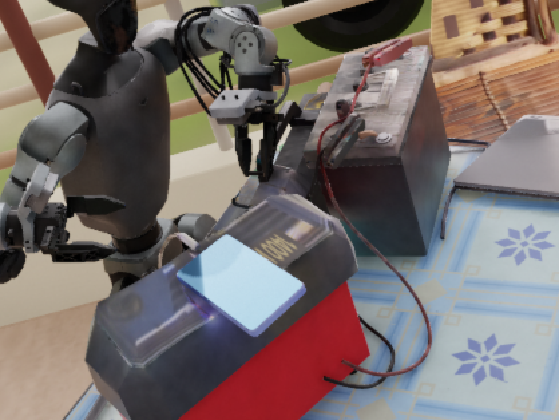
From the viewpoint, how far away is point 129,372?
922 millimetres

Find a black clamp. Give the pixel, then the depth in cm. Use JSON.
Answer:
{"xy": [344, 141], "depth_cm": 114.7}

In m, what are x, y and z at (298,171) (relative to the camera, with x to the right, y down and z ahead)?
(0.029, -0.056, 1.253)

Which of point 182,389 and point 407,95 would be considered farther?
point 407,95

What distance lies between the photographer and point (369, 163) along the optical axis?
1171 millimetres

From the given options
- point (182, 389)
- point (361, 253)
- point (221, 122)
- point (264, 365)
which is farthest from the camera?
point (361, 253)

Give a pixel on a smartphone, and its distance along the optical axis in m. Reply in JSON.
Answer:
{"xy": [261, 281], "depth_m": 0.954}

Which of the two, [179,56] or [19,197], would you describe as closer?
[19,197]

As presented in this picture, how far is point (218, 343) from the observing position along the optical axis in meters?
0.958

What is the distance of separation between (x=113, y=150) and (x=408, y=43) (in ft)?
1.579

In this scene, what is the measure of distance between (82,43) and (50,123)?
0.138 metres

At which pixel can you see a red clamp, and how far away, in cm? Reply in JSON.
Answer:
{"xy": [384, 51], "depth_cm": 124.4}

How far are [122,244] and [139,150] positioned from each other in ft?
0.773

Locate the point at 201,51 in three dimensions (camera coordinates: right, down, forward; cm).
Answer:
(-12.7, -25.7, 137.9)

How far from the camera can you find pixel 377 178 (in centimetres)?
119.1

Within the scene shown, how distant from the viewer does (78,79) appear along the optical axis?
1.302 meters

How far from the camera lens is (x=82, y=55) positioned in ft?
4.271

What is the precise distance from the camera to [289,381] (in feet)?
3.423

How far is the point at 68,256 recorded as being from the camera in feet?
3.511

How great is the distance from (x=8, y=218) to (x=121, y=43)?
331mm
